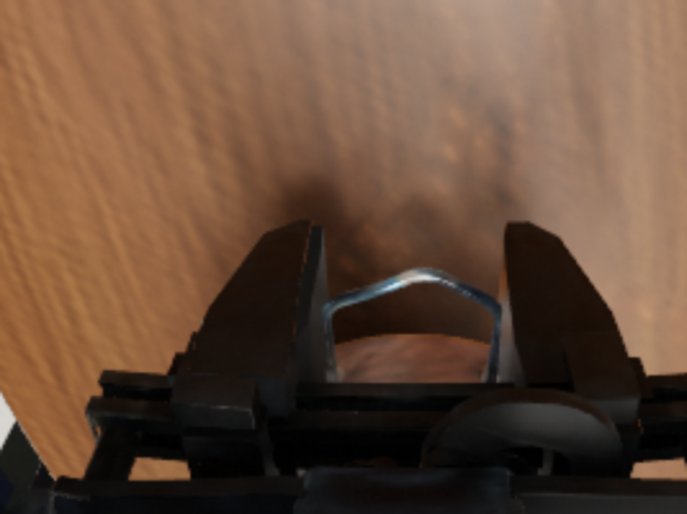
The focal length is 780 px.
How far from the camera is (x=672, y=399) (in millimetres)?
116

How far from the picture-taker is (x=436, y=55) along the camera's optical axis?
156 mm

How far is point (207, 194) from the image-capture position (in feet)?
0.581

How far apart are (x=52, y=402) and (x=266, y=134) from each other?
111 mm

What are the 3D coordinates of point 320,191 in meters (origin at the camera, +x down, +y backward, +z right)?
(-0.015, -0.175, -0.005)

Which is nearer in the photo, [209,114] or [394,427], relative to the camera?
[394,427]

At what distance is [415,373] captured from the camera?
0.158 meters

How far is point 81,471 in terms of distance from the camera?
0.234 metres

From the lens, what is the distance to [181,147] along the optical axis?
17.1 cm

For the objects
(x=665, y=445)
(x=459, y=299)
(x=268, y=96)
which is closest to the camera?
(x=665, y=445)

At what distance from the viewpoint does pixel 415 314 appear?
0.191 metres

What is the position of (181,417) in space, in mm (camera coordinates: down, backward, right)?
(24, -110, -23)

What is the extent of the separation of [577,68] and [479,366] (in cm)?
6.7

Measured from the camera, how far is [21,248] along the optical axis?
0.622 feet

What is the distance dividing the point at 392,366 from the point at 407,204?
0.124ft

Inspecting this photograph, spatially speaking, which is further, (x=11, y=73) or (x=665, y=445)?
(x=11, y=73)

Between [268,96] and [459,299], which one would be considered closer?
[268,96]

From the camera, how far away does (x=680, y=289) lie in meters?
0.184

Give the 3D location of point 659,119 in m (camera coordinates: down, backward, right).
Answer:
(-0.029, -0.160, 0.070)

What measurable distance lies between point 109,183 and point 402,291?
74 mm

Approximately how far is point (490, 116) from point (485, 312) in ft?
0.170

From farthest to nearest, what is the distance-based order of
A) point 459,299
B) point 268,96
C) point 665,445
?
point 459,299 > point 268,96 > point 665,445

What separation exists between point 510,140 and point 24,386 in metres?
0.155
